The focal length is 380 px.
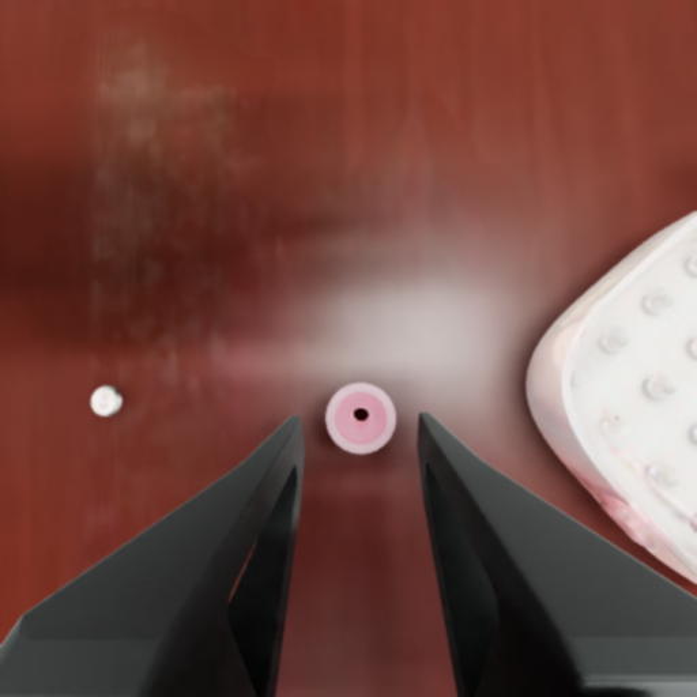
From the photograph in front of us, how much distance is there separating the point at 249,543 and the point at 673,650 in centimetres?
5.8

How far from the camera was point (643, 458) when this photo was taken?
0.460ft

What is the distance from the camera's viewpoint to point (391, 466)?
146mm

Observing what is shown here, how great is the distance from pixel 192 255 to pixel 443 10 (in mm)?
154

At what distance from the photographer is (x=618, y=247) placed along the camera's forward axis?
0.497 ft

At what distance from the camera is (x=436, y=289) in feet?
0.501

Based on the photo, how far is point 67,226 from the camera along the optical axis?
0.534 ft

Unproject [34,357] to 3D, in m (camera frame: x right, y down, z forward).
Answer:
(-0.131, 0.004, 0.157)

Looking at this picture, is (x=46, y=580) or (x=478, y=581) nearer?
(x=478, y=581)

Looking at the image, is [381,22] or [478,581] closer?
[478,581]

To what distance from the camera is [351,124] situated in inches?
6.37

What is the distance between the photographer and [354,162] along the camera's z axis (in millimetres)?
160

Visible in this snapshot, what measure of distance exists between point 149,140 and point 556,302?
0.611 ft

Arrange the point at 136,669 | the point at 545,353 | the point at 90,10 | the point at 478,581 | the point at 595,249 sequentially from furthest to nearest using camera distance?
1. the point at 90,10
2. the point at 595,249
3. the point at 545,353
4. the point at 478,581
5. the point at 136,669

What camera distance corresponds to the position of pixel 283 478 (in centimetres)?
9.0

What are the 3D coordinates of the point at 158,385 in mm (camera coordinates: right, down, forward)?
(-78, 15, 154)

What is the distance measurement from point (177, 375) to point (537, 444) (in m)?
0.145
